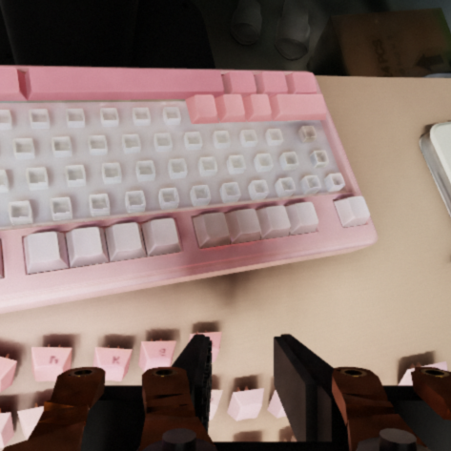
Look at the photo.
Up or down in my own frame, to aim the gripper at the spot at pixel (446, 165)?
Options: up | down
up

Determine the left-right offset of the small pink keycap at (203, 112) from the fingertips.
Left 20 millimetres

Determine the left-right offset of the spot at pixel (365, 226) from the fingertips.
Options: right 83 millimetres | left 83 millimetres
right 83 millimetres

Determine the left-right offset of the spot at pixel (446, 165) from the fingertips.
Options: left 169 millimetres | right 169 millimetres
right 169 millimetres

